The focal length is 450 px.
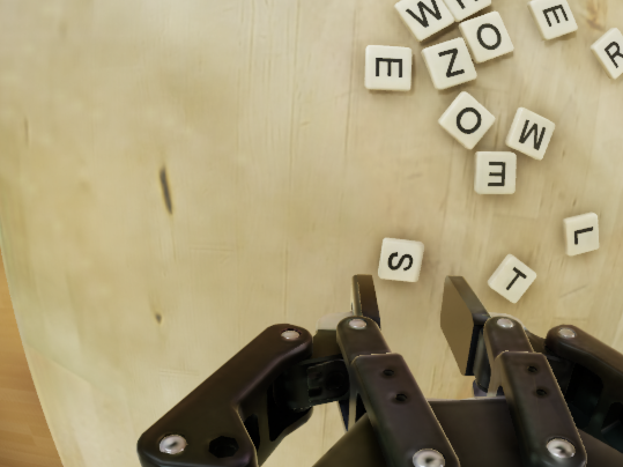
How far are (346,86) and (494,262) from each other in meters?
0.11

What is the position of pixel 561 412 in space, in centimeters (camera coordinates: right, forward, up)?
(5.1, 7.7, -3.4)

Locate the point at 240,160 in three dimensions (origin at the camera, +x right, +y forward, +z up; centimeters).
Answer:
(-3.1, 19.7, 3.3)

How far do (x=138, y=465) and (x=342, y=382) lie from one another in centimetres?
21.4

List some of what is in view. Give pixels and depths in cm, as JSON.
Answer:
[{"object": "letter tile", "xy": [505, 281], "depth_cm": 20.4}]

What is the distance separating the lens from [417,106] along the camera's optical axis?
18.8 cm

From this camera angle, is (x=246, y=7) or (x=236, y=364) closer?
(x=236, y=364)

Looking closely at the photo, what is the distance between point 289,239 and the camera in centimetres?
20.7

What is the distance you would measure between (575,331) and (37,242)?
0.800ft

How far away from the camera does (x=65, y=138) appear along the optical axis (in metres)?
0.20

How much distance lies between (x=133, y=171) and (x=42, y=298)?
9.5 cm

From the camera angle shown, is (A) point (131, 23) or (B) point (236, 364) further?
(A) point (131, 23)

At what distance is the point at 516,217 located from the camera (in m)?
0.20

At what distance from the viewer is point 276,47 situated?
0.599 ft

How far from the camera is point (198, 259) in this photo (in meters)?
0.21

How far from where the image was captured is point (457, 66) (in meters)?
0.18

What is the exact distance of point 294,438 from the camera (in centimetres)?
24.2

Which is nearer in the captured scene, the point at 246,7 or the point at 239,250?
the point at 246,7
